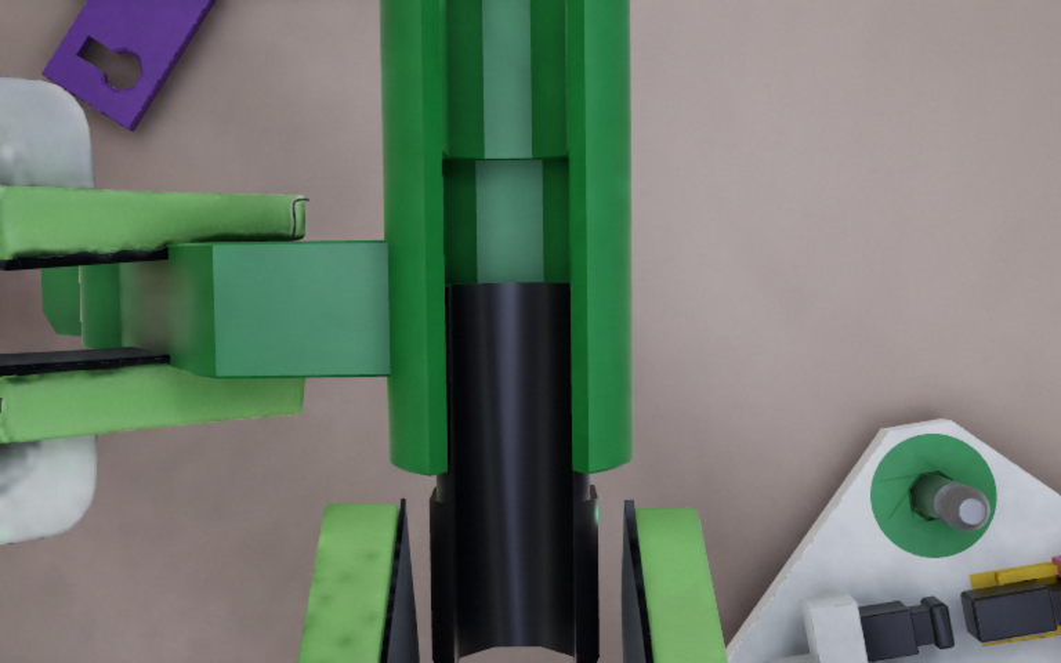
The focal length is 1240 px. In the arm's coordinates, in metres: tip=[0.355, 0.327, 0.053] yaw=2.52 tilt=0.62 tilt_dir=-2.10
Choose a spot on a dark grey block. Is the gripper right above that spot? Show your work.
Dark grey block: at (1017, 611)
Going straight down, the gripper lands at: (522, 568)
Error right in the image ≈ 0.106 m
Error up in the image ≈ -0.037 m
Image right, in the arm's axes = (cos(yaw), sin(yaw)) = (cos(2.52), sin(2.52)) = (-0.813, 0.582)
Image up, in the arm's axes = (-sin(yaw), cos(yaw)) = (-0.582, -0.813)
Move = error right × image right + error up × image up = 0.106 × (-0.813, 0.582) + (-0.037) × (-0.582, -0.813) = (-0.065, 0.092) m
Goal = tip + move = (0.355, 0.327) + (-0.065, 0.092) = (0.290, 0.419) m
Distance to move = √((-0.065)² + 0.092²) = 0.113 m
Lined up (within 0.02 m)? 0.113 ≥ 0.02, so no
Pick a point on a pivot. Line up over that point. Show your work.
Pivot: at (949, 493)
Going straight down, the gripper lands at: (522, 568)
Error right in the image ≈ 0.086 m
Error up in the image ≈ -0.007 m (as if seen from straight overhead; perspective puts the point's pixel above the landing spot)
Image right, in the arm's axes = (cos(yaw), sin(yaw)) = (cos(2.52), sin(2.52)) = (-0.813, 0.582)
Image up, in the arm's axes = (-sin(yaw), cos(yaw)) = (-0.582, -0.813)
Move = error right × image right + error up × image up = 0.086 × (-0.813, 0.582) + (-0.007) × (-0.582, -0.813) = (-0.066, 0.056) m
Goal = tip + move = (0.355, 0.327) + (-0.066, 0.056) = (0.289, 0.383) m
Distance to move = √((-0.066)² + 0.056²) = 0.087 m
Lined up to begin with (within 0.02 m)? 0.087 ≥ 0.02, so no
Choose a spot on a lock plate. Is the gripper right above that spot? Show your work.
Lock plate: at (148, 32)
Going straight down, the gripper lands at: (522, 568)
Error right in the image ≈ -0.120 m
Error up in the image ≈ 0.114 m
Image right, in the arm's axes = (cos(yaw), sin(yaw)) = (cos(2.52), sin(2.52)) = (-0.813, 0.582)
Image up, in the arm's axes = (-sin(yaw), cos(yaw)) = (-0.582, -0.813)
Move = error right × image right + error up × image up = -0.120 × (-0.813, 0.582) + 0.114 × (-0.582, -0.813) = (0.031, -0.163) m
Goal = tip + move = (0.355, 0.327) + (0.031, -0.163) = (0.386, 0.164) m
Distance to move = √(0.031² + (-0.163)²) = 0.166 m
Lined up (within 0.02 m)? 0.166 ≥ 0.02, so no
